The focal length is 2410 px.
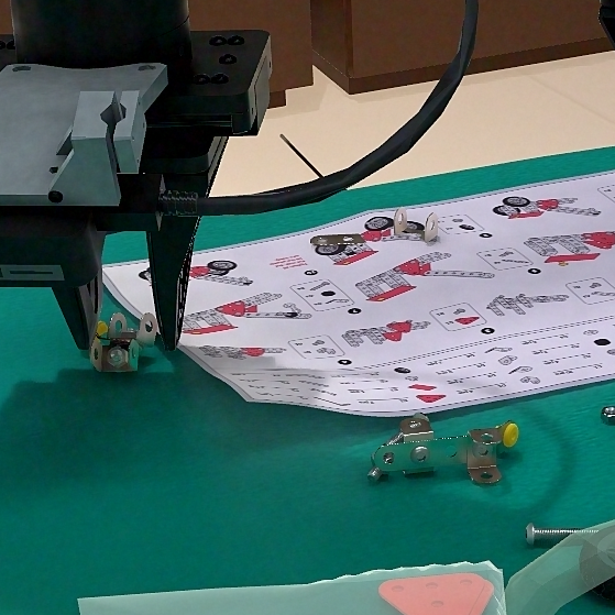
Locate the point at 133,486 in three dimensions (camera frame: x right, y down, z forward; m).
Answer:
(-0.055, 0.057, 0.763)

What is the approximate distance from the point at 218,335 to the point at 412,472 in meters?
0.120

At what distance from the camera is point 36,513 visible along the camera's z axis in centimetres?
75.1

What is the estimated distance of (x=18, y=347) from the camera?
2.822ft

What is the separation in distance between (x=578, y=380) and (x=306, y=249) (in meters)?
0.152

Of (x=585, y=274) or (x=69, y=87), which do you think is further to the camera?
(x=585, y=274)

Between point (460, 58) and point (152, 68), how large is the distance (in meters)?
0.097

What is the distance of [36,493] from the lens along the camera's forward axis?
2.500 ft

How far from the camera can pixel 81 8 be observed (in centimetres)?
75.1

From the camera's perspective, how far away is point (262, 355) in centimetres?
83.3

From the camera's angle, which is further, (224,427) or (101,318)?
(101,318)

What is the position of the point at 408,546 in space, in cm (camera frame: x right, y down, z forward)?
(3.0, 7.2, 72.3)

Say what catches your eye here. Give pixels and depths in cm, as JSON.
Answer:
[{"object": "long silver bolt", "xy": [539, 531], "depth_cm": 71.8}, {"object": "silver sub assembly", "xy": [476, 454], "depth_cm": 75.9}, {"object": "metal bracket assembly", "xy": [121, 355], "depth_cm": 83.5}, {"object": "clear bag", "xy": [536, 584], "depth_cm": 68.7}, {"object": "small bracket", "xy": [431, 233], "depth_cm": 92.3}]

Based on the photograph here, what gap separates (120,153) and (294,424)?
14.3cm

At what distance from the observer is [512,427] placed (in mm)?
767

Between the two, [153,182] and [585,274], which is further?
[585,274]

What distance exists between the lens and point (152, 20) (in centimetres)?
76.0

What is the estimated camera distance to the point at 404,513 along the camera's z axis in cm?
74.1
